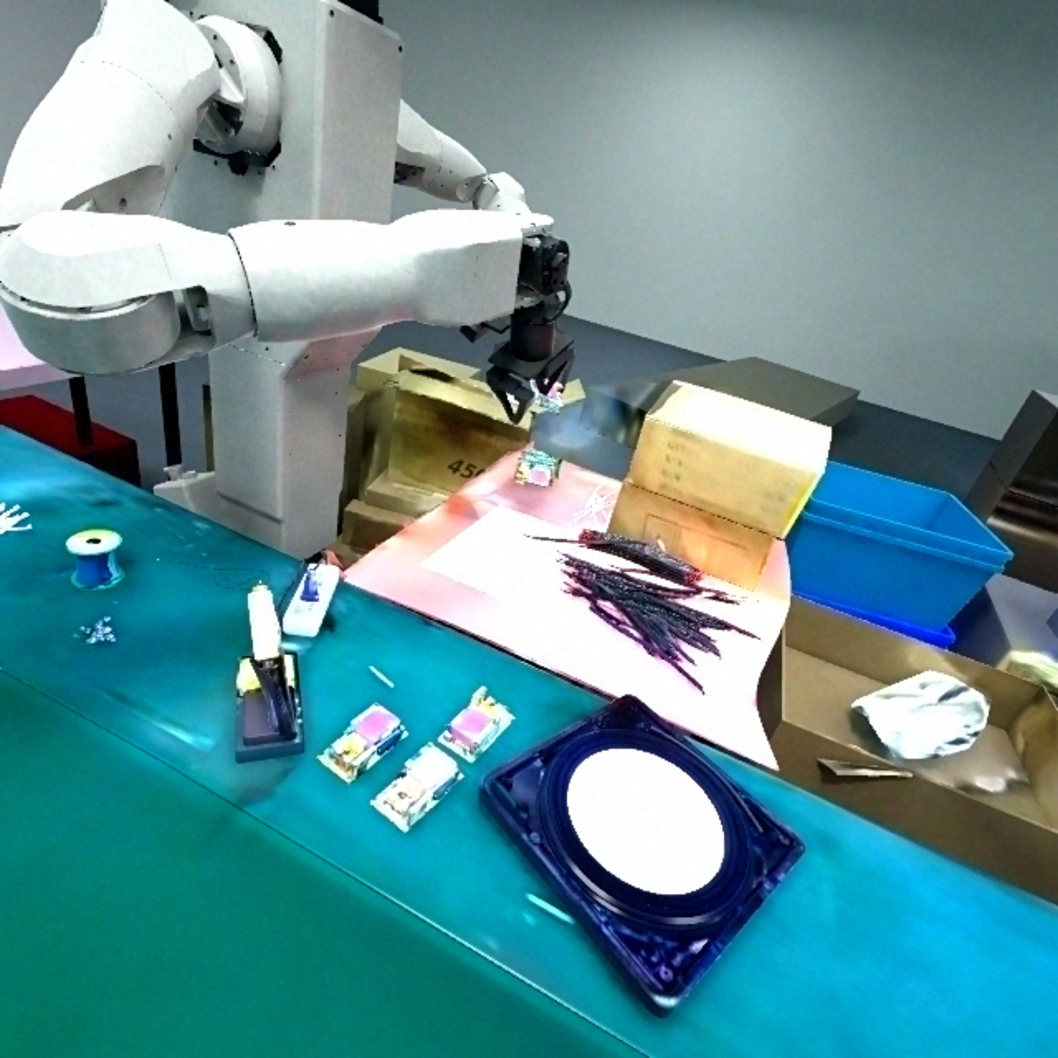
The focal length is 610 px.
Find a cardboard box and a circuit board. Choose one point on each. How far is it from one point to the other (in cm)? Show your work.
Cardboard box: pixel (716, 458), depth ≈ 103.8 cm
Circuit board: pixel (443, 772), depth ≈ 63.0 cm
Offset across the image ≈ 55.5 cm
Depth offset = 103.8 − 63.0 = 40.8 cm
Total distance = √(offset across the image² + depth offset²) = √(55.5² + 40.8²) = 68.9 cm
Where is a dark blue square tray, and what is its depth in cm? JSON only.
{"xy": [620, 800], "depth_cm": 63.6}
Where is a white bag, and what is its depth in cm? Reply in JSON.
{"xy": [946, 716], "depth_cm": 120.4}
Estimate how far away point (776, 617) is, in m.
1.054
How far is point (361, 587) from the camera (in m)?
0.912
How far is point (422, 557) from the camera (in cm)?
101.2
